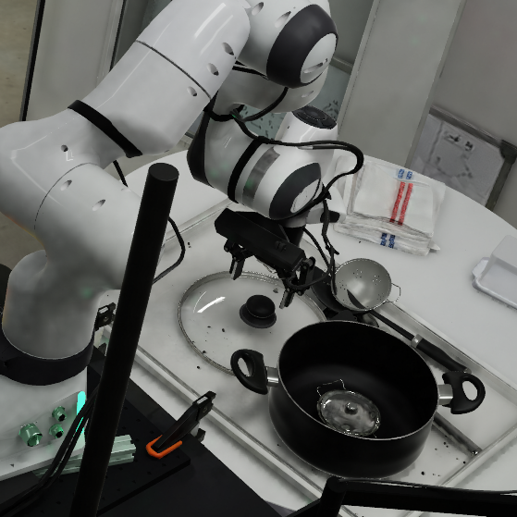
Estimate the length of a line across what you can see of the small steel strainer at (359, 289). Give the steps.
Actual size ≈ 9.6 cm
Opposite edges: (341, 304), (385, 269)
Size in the image = √((385 - 341)² + (304 - 269)²) = 56 px
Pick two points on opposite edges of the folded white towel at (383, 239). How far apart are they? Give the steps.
Actual size ≈ 17.5 cm
Opposite edges: (340, 233), (440, 248)
Size in the image = √((440 - 340)² + (248 - 233)²) = 101 px
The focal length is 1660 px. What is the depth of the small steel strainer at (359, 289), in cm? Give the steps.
Depth = focal length × actual size / size in the image = 1660 × 9.6 / 56 = 284.6 cm
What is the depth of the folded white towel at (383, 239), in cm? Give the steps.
Depth = focal length × actual size / size in the image = 1660 × 17.5 / 101 = 287.6 cm
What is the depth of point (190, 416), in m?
2.155
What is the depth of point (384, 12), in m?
3.306
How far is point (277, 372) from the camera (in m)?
2.400
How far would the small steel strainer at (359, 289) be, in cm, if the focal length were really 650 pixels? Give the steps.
Depth = focal length × actual size / size in the image = 650 × 9.6 / 56 = 111.4 cm
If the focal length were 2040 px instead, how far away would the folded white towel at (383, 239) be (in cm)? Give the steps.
Depth = focal length × actual size / size in the image = 2040 × 17.5 / 101 = 353.5 cm
